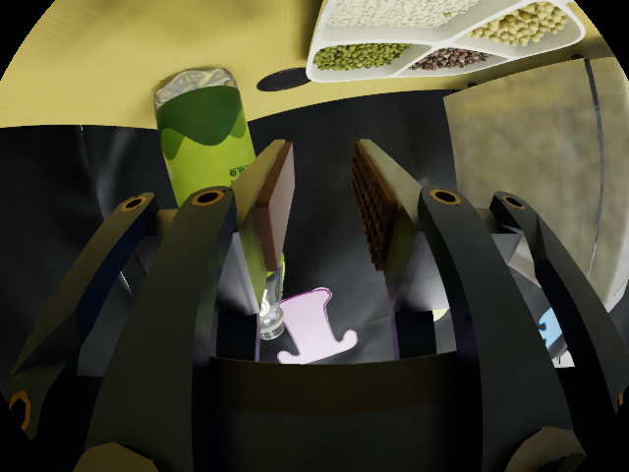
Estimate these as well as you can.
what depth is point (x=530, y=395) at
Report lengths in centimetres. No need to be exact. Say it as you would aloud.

one centimetre

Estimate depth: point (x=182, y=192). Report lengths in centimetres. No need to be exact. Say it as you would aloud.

thirteen centimetres

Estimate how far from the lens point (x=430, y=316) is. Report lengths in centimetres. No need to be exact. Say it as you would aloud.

five centimetres

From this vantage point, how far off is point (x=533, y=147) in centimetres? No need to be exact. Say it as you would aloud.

sixteen centimetres

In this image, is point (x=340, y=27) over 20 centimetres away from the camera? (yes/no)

no

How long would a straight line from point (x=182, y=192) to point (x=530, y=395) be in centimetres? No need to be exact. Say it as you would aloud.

sixteen centimetres

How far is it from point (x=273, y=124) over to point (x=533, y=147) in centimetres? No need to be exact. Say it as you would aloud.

forty-seven centimetres

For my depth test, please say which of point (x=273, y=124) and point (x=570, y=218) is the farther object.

point (x=273, y=124)

